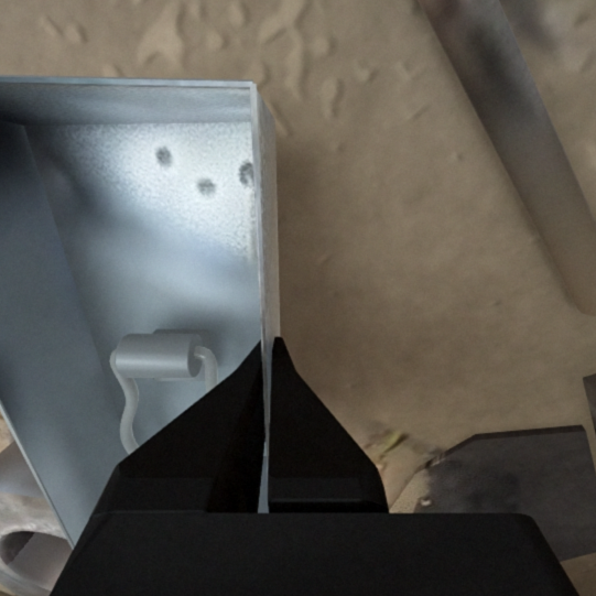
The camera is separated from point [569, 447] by 20.4 cm.
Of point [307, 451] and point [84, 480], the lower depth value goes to point [307, 451].
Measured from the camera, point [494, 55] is 11.2 cm away.
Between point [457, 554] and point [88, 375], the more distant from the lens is point [88, 375].
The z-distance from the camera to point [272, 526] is 4.1 cm.
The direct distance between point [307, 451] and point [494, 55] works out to 15.2 cm.
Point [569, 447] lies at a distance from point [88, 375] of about 31.1 cm.
